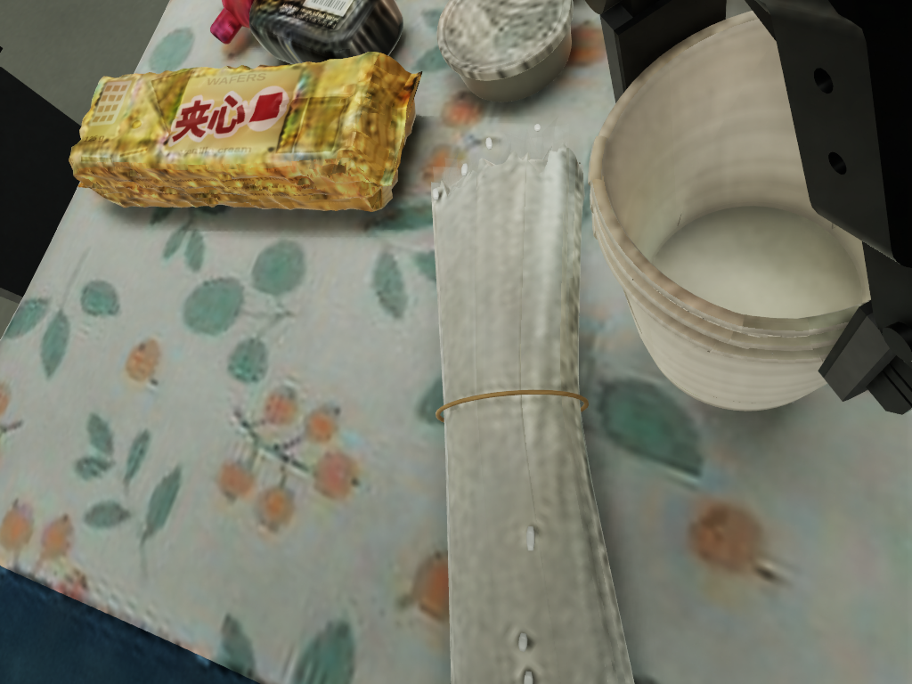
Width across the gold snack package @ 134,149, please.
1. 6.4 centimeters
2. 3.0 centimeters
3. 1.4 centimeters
1. 6.4 centimeters
